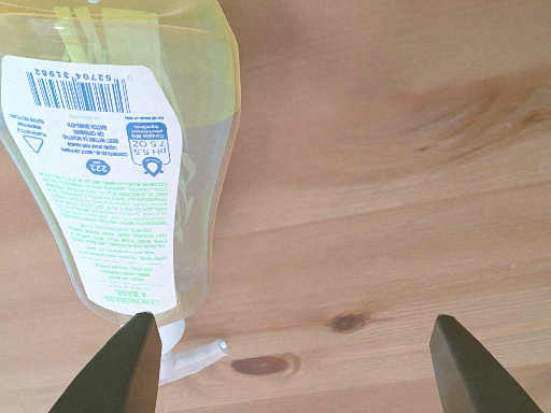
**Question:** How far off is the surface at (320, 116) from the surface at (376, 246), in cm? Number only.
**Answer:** 7.2

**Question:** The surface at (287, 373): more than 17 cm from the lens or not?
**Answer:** yes

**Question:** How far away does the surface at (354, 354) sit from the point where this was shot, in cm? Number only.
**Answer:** 27.4

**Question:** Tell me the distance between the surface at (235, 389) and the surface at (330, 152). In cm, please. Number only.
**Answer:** 17.8

